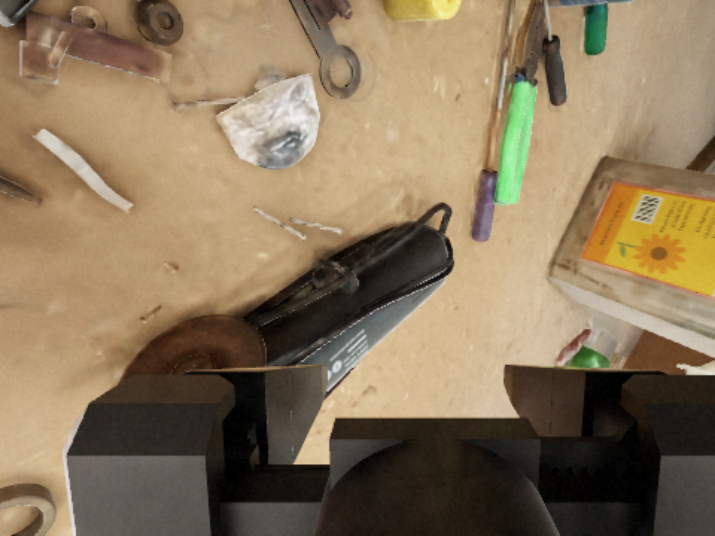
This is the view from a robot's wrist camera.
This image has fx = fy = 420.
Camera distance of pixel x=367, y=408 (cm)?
About 52.1 centimetres.

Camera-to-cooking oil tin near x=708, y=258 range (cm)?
About 55.2 centimetres.

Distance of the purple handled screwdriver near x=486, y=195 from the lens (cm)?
About 49.5 centimetres.

